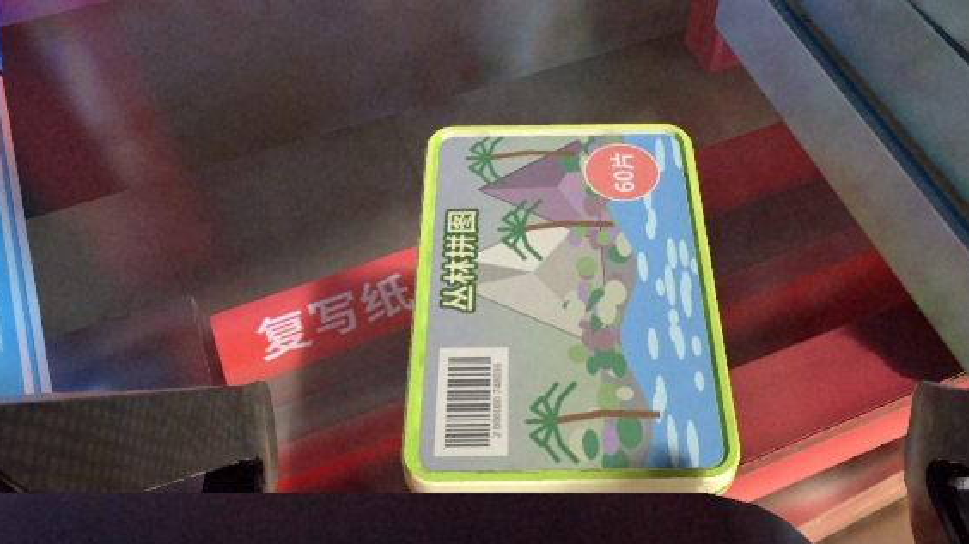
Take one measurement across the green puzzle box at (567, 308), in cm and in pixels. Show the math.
Physical span ≈ 6.5 cm
Edges: (412, 307), (718, 309)
Span in pixels = √((718 − 412)² + (309 − 307)²) = 306 px
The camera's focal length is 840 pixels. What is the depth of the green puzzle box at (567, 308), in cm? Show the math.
Distance = focal length × physical span / span in pixels = 840 × 6.5 / 306 = 17.8 cm
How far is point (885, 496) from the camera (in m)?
0.321
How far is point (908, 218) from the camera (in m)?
0.195
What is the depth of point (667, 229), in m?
0.190
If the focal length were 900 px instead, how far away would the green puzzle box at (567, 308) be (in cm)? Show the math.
Distance = focal length × physical span / span in pixels = 900 × 6.5 / 306 = 19.1 cm
